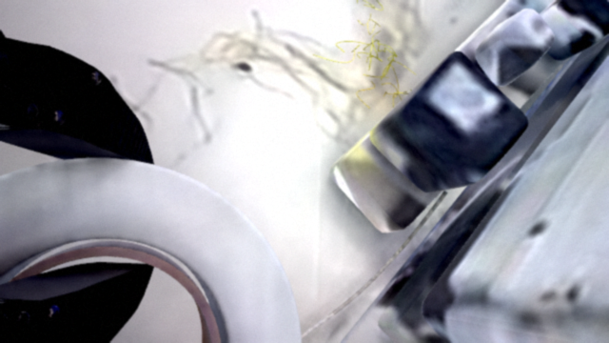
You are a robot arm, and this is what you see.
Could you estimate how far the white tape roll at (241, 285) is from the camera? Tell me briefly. About 17.2 centimetres.
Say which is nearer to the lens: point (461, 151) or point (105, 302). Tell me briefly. Point (105, 302).
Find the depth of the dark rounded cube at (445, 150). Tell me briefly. It's 24.2 centimetres away.
